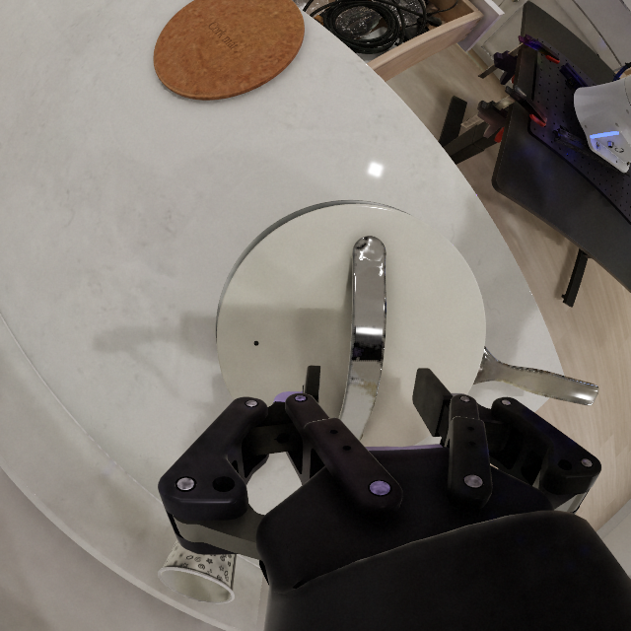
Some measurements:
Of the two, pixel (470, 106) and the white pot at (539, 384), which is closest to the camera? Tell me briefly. Should be the white pot at (539, 384).
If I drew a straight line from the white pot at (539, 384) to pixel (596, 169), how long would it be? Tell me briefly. The distance is about 625 mm.
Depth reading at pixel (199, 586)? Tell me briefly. It's roughly 287 mm from the lens.
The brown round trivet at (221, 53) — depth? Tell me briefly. Approximately 245 mm.
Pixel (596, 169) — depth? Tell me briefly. Looks like 436 mm.
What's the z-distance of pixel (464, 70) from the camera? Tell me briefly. That's 1009 mm.
